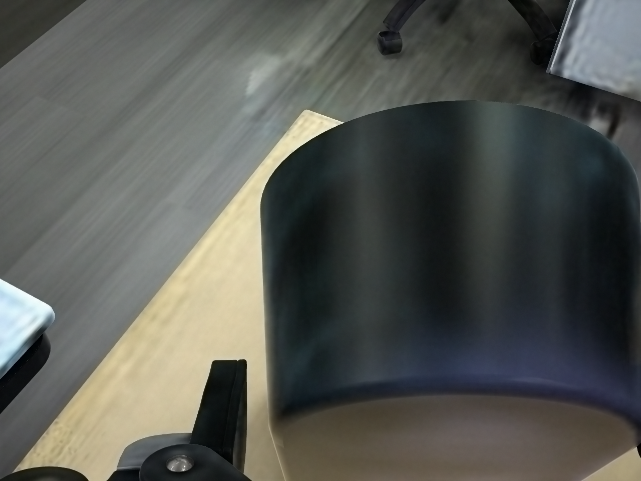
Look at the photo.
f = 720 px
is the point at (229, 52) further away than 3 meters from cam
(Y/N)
N

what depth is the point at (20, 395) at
1.22 meters

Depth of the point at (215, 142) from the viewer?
1.61 meters

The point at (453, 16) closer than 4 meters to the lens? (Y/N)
Y

